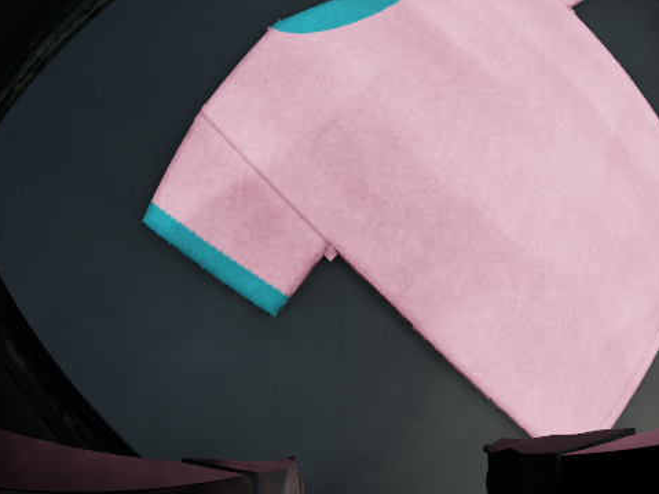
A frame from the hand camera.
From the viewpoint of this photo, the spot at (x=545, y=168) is 211 mm away.
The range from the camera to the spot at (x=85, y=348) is 192 mm.
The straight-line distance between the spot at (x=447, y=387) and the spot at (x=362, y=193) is 132 mm.
